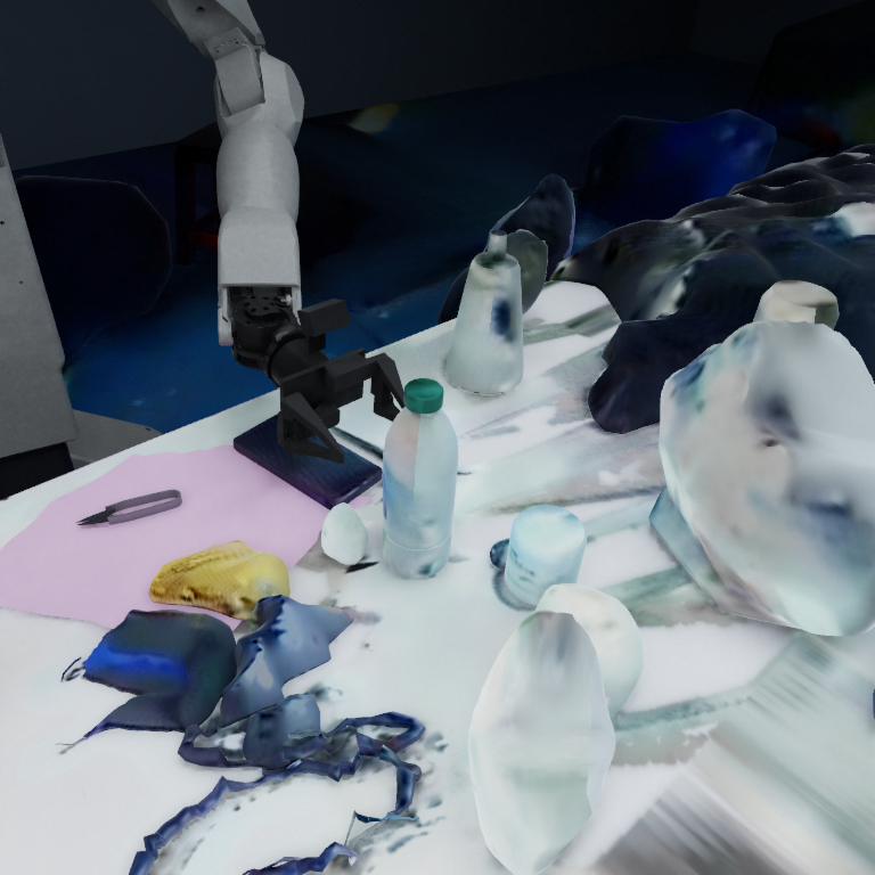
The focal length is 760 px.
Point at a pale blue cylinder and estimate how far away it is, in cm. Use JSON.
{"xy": [547, 530], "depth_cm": 70.3}
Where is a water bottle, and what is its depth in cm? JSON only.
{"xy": [430, 485], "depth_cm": 67.1}
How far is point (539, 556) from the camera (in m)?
0.69
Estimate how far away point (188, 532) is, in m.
0.78
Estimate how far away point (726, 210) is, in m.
1.28
